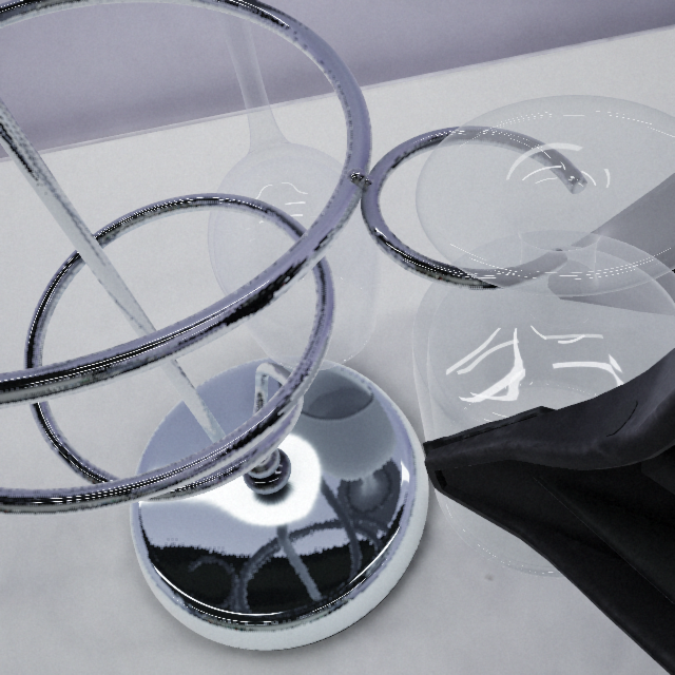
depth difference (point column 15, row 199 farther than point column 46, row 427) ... 35.8 centimetres.
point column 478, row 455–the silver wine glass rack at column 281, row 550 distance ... 20.0 centimetres.
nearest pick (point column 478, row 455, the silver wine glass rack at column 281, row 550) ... Point column 478, row 455.
